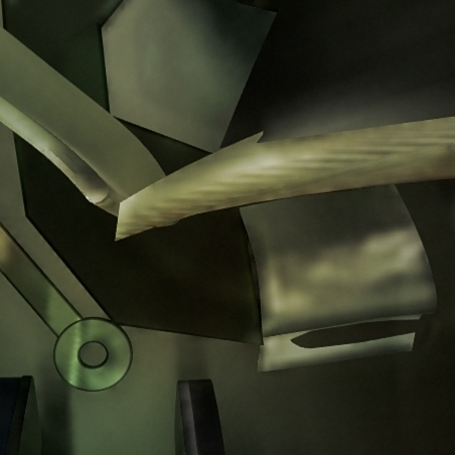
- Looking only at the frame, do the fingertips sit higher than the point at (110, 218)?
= no
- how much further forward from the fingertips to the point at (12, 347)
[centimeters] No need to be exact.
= 3
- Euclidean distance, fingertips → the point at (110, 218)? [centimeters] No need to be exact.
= 5
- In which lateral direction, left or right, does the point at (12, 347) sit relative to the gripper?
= left
